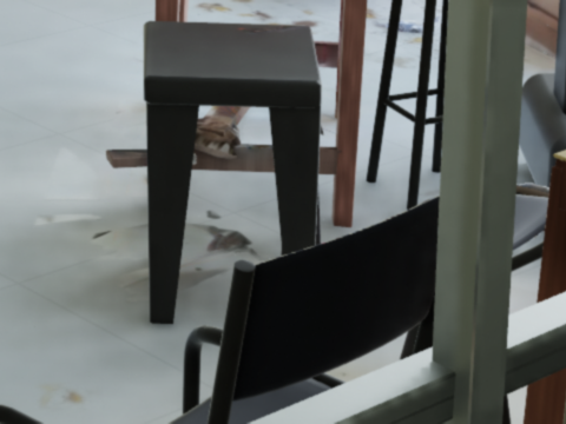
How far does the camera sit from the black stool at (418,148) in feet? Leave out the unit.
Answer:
16.6
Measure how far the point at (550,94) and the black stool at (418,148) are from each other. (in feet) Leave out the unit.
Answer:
1.1
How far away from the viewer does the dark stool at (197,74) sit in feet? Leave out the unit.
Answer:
14.2
